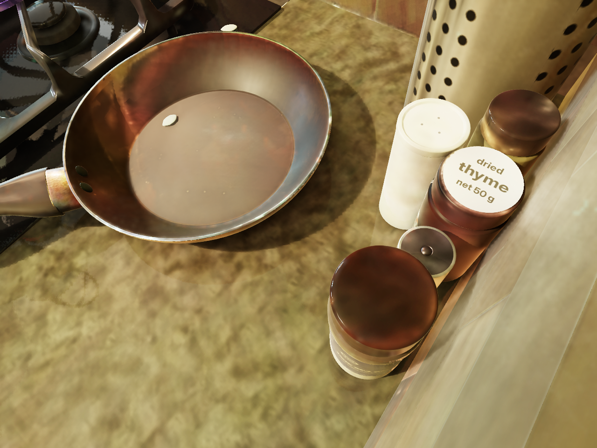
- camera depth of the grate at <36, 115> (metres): 0.322
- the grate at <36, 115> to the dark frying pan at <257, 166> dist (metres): 0.191
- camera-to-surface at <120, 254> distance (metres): 0.288
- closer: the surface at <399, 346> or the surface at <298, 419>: surface at <399, 346>
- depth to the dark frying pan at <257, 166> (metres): 0.311
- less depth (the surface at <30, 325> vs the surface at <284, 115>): surface at <30, 325>
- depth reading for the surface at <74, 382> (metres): 0.248
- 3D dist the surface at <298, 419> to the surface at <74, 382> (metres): 0.146
